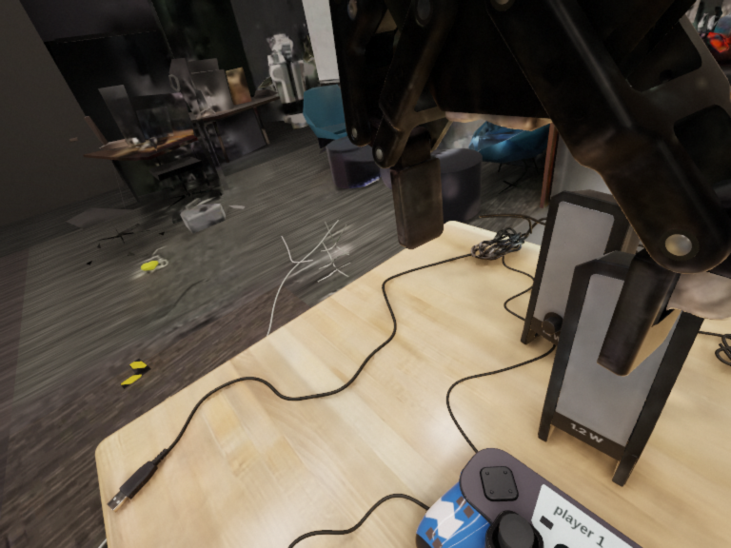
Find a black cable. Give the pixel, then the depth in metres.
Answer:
[304, 537], 0.251 metres

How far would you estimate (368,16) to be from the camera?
0.113m

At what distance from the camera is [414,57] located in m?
0.094

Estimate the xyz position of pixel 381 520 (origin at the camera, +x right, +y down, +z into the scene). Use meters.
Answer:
(0.012, 0.189, 0.267)

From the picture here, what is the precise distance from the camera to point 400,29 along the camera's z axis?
10.4cm

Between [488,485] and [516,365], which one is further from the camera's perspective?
[516,365]

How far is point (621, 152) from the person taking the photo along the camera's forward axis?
0.063 m

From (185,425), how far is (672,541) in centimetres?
41.4

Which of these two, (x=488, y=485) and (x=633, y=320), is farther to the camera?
(x=488, y=485)

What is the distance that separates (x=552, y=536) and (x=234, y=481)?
25.3cm

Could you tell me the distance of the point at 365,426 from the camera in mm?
333

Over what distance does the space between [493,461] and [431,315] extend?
0.210 m

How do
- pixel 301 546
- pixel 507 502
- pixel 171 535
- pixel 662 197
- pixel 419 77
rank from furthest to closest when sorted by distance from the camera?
1. pixel 171 535
2. pixel 301 546
3. pixel 507 502
4. pixel 419 77
5. pixel 662 197

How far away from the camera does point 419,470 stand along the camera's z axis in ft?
0.959

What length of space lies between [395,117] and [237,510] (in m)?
0.328

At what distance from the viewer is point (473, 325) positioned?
0.415 m

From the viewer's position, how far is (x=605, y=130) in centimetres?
6.2

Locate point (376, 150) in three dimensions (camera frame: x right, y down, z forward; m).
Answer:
(0.004, -0.049, 0.139)

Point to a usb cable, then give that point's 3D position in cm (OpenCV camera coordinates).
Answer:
(136, 479), at (-21.1, 19.0, 32.2)
